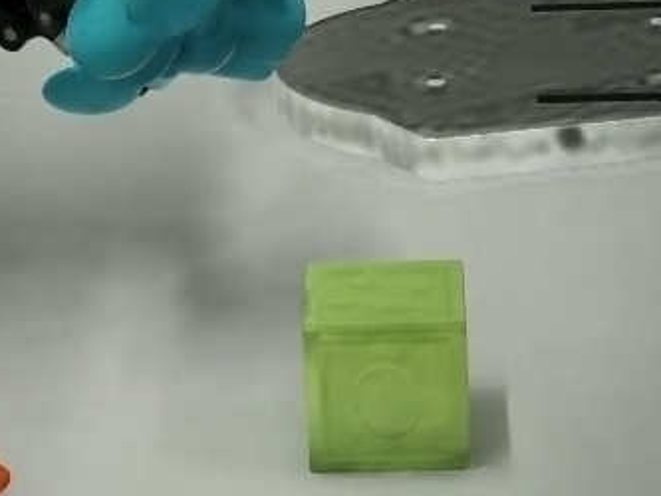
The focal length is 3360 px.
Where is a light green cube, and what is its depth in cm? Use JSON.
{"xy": [405, 328], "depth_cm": 111.5}
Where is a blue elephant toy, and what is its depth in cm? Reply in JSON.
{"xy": [219, 18], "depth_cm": 118.1}
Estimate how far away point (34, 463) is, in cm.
115.7
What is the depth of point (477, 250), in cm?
130.2
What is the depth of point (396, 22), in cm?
149.2
